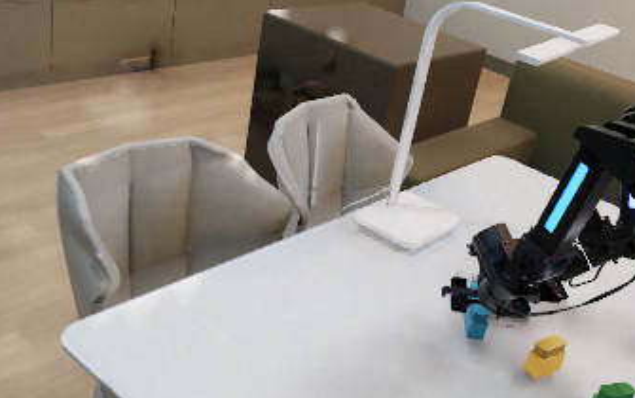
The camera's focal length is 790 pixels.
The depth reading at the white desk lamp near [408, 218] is 1.74 m.
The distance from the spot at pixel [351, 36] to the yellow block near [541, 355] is 1.64 m.
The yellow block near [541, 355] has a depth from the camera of 1.32 m.
